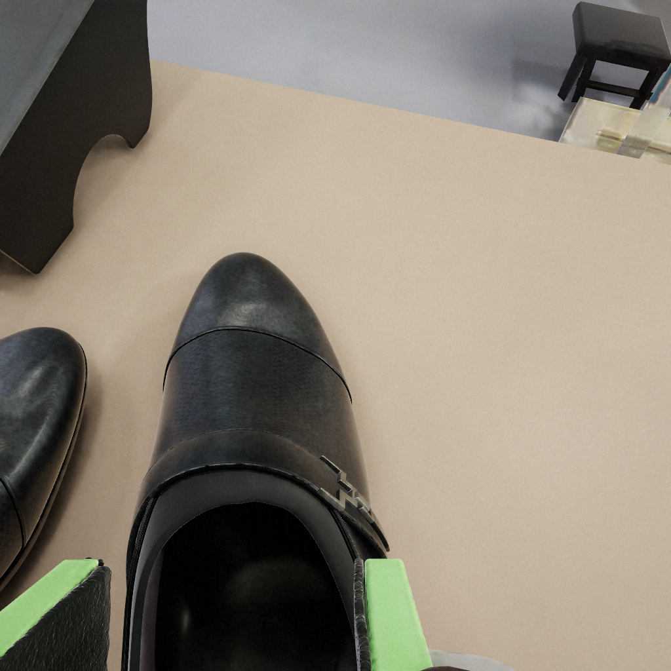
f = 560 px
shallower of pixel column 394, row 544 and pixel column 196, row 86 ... pixel column 394, row 544
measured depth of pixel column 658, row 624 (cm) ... 25
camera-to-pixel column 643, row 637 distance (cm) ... 24
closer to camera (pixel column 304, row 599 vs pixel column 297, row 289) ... pixel column 304, row 599
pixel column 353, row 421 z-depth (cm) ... 25
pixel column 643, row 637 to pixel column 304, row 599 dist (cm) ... 15
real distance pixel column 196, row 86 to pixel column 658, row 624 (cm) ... 45
